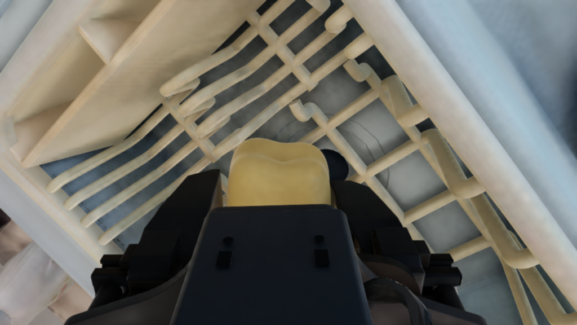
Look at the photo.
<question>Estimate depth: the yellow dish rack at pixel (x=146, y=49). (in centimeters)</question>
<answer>approx. 12.3 centimeters</answer>
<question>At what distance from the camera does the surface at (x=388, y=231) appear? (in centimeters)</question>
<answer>approx. 11.9 centimeters</answer>
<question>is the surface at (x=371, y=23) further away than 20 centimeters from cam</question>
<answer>no</answer>
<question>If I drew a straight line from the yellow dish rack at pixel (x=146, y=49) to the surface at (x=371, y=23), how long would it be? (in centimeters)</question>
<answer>approx. 6.3 centimeters</answer>
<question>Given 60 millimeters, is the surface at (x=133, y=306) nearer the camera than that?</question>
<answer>no</answer>
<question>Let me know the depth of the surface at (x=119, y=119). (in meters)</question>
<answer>approx. 0.157 meters</answer>
